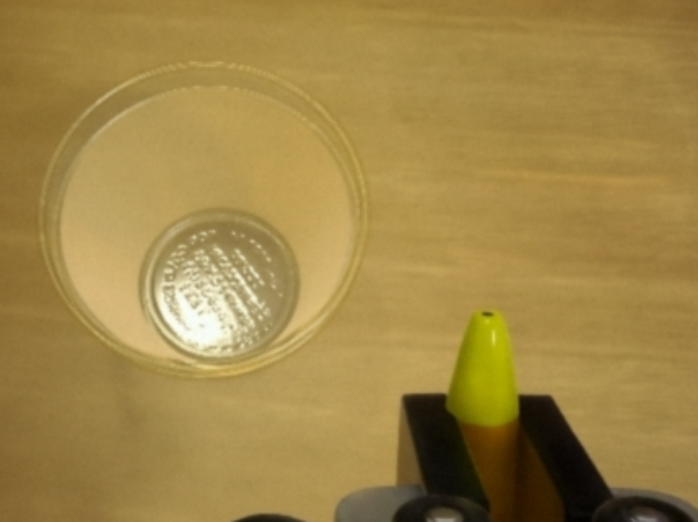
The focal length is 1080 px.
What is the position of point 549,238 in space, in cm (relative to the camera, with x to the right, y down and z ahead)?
(7.1, -0.8, 39.0)

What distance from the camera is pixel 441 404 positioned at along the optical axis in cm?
16.2

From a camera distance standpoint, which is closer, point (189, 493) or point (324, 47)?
point (189, 493)

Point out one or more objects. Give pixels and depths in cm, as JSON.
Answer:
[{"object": "clear cup", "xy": [176, 208], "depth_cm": 37.0}]

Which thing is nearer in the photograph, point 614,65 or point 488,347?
point 488,347

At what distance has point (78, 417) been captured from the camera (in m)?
0.36

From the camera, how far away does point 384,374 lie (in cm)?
37.1

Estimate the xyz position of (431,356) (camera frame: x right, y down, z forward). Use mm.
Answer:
(29, 33, 374)

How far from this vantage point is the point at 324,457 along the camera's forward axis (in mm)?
362

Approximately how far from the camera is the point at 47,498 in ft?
1.16

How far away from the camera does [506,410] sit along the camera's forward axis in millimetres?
157

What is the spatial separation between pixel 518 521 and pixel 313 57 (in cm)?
27.8

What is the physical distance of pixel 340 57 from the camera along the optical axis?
1.342 ft

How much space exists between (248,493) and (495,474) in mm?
211

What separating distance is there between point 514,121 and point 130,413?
175mm

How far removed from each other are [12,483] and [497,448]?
242mm

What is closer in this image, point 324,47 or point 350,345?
point 350,345

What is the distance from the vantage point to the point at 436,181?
39.5cm
